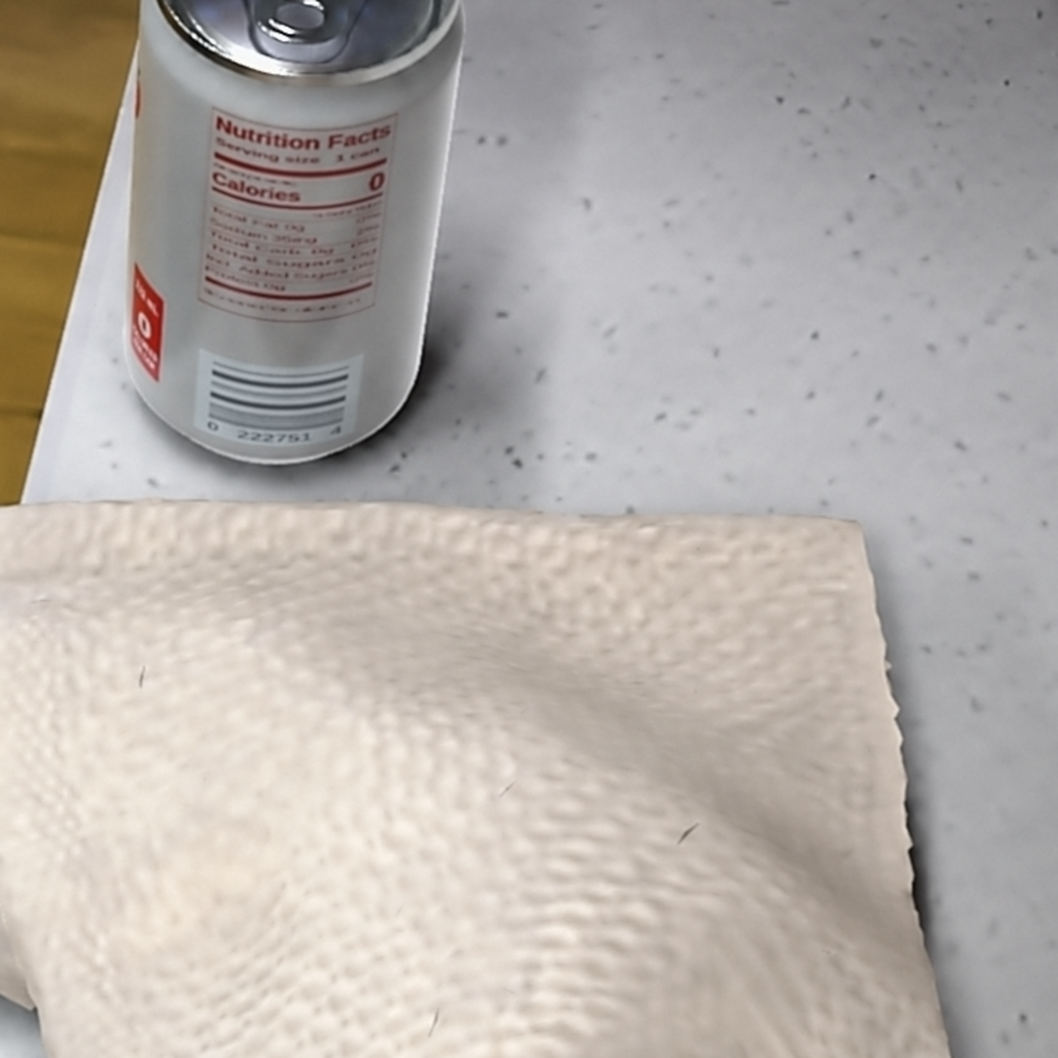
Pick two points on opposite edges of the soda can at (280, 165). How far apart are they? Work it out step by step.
True size ≈ 5.6 cm
Opposite edges: (133, 156), (444, 177)
Size in the image = √((444 − 133)² + (177 − 156)²) = 312 px
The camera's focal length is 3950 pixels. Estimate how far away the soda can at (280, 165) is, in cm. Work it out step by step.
Distance from the camera = focal length × true size ÷ size in the image = 3950 × 5.6 ÷ 312 = 70.9 cm
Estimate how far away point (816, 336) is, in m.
0.780
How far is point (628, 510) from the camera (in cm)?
74.8
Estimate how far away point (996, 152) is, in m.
0.815
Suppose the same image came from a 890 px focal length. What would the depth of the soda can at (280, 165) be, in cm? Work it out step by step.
Distance from the camera = focal length × true size ÷ size in the image = 890 × 5.6 ÷ 312 = 16.0 cm
